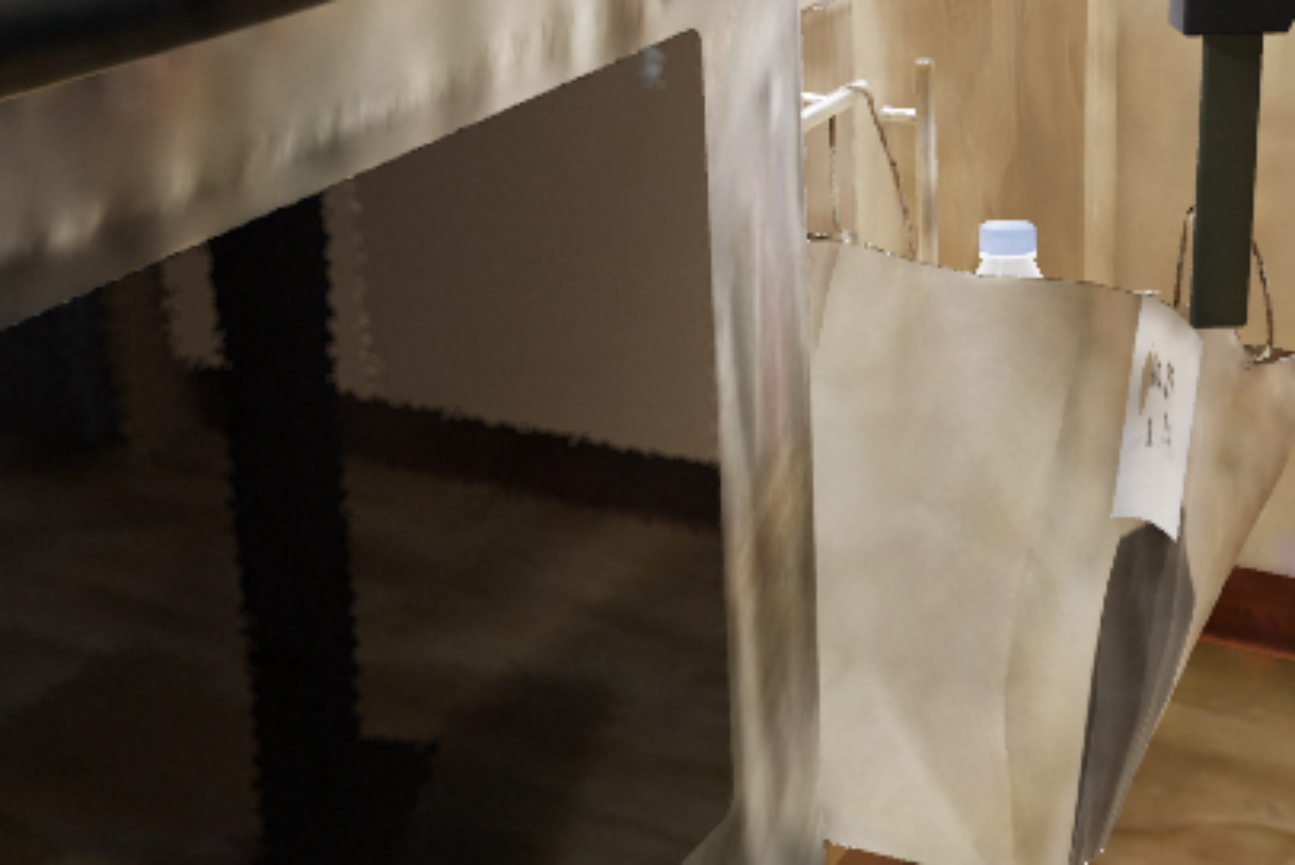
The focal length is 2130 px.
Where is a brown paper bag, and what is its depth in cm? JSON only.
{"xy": [1015, 515], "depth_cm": 116.4}
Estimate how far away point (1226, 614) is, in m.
1.859
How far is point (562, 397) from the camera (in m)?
0.835
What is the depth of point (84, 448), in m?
0.616
